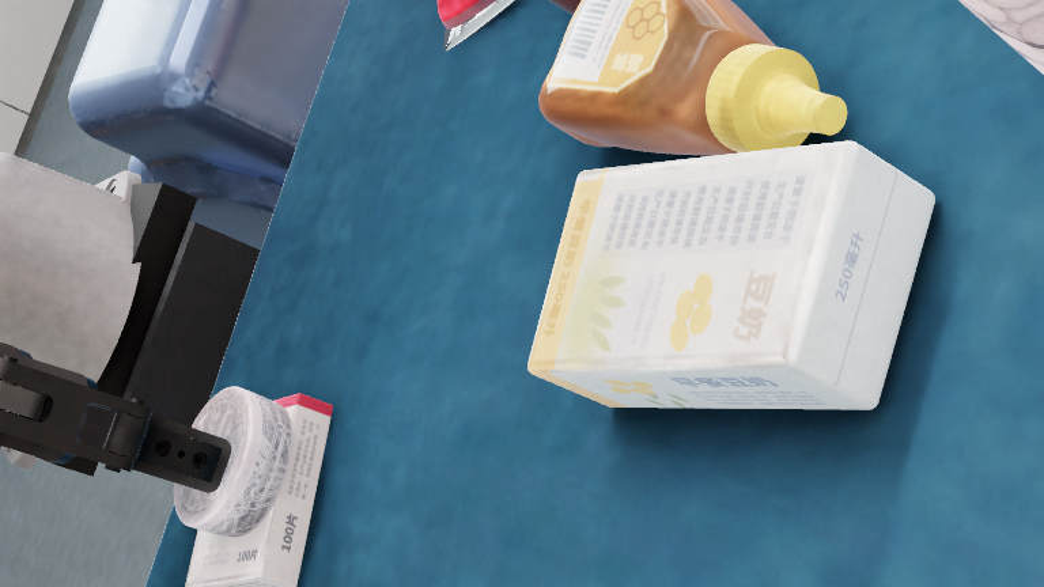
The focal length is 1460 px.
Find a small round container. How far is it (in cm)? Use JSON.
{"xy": [261, 499], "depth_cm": 60.4}
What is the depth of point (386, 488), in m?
0.582
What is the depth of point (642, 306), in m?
0.436
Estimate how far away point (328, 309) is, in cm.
67.4
